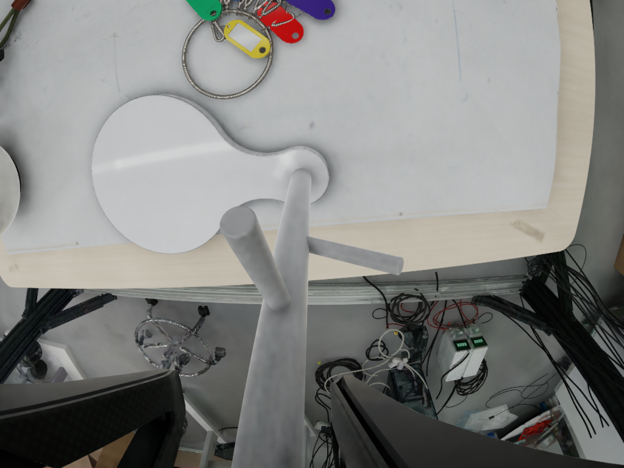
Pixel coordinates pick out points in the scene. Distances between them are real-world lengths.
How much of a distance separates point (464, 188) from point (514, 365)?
166.3 centimetres

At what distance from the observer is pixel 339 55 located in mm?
237

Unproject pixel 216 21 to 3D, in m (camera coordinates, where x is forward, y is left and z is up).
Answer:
(0.219, 0.085, 0.189)

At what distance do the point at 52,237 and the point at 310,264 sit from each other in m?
0.357

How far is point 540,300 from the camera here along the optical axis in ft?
3.163

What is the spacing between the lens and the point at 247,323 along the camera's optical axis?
119.7cm

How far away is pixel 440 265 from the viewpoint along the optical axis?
35.1 centimetres

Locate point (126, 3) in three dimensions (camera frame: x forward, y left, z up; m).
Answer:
(0.204, 0.183, 0.226)

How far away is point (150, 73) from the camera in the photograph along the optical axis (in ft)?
0.784

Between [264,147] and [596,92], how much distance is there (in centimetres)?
132.9

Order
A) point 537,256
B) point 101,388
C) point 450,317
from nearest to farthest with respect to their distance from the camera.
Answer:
point 101,388 → point 537,256 → point 450,317

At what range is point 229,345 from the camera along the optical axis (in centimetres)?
125.7

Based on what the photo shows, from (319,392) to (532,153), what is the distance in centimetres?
144.6

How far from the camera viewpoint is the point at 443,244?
339 millimetres

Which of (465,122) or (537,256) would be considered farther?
(537,256)

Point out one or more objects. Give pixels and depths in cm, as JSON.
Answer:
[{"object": "key ring", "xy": [277, 17], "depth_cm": 21.9}, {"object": "white peg stand", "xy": [183, 167], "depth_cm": 26.6}]

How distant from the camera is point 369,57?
0.236 metres

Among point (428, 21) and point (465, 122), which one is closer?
point (428, 21)
